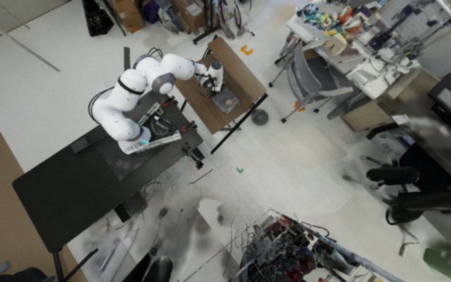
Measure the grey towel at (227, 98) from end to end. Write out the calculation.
Real size ~ 17.6 cm
Opposite edges: (217, 107), (234, 94)
Size in the image = sqrt((234 - 217)**2 + (107 - 94)**2) = 21 px
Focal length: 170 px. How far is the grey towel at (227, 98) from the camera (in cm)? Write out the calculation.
Depth = focal length * real size / size in the image = 170 * 17.6 / 21 = 142.5 cm
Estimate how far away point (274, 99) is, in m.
2.237
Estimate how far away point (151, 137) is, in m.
1.262
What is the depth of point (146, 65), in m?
0.784
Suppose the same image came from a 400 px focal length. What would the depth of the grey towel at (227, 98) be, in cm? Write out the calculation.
Depth = focal length * real size / size in the image = 400 * 17.6 / 21 = 335.2 cm
